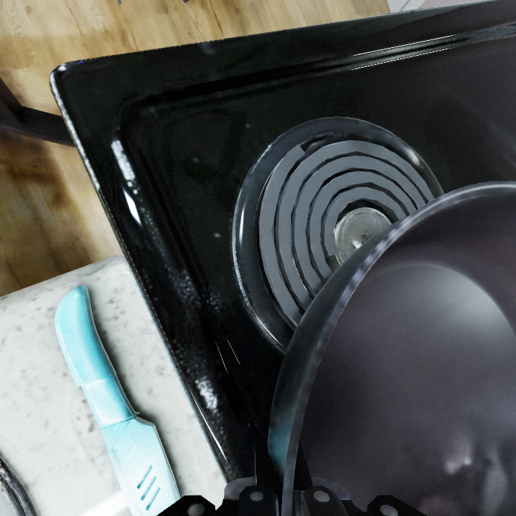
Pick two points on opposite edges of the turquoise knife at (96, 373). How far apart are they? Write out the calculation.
Actual size ~ 8.7 cm
Endpoints: (64, 297), (117, 422)
Apparent size = sqrt((117 - 64)**2 + (422 - 297)**2) = 136 px
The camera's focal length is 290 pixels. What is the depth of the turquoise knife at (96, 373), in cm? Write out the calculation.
Distance from the camera = focal length * actual size / apparent size = 290 * 8.7 / 136 = 18.6 cm
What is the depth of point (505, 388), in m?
0.216
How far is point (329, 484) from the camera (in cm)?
10.5
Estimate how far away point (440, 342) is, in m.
0.201
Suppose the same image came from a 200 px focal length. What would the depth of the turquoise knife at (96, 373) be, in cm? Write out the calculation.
Distance from the camera = focal length * actual size / apparent size = 200 * 8.7 / 136 = 12.8 cm
